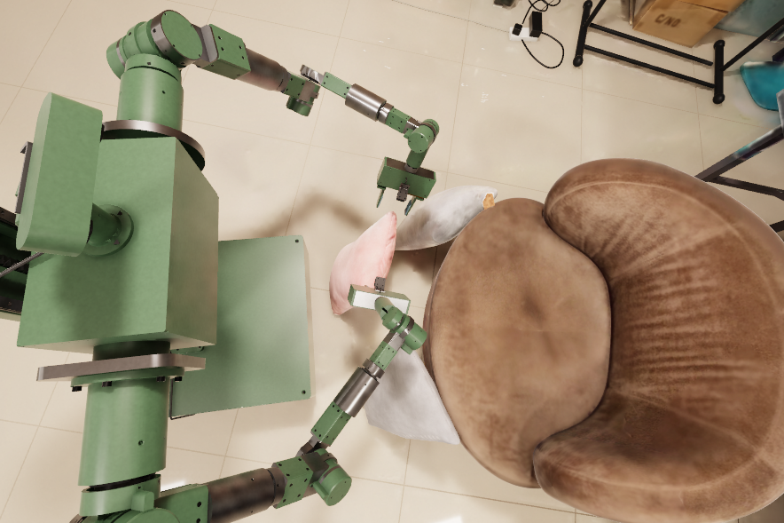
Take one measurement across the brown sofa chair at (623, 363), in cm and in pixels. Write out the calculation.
Actual span ~ 83.1 cm
Opposite edges: (569, 506), (695, 177)
Apparent span = sqrt((695 - 569)**2 + (506 - 177)**2) = 352 px
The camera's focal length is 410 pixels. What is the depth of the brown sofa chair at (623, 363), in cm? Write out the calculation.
Depth = focal length * actual span / apparent span = 410 * 83.1 / 352 = 96.8 cm
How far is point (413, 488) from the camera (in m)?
1.379
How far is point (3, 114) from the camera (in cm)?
164.5
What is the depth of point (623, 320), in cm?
117.8
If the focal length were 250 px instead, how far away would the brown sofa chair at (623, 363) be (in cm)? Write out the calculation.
Depth = focal length * actual span / apparent span = 250 * 83.1 / 352 = 59.0 cm
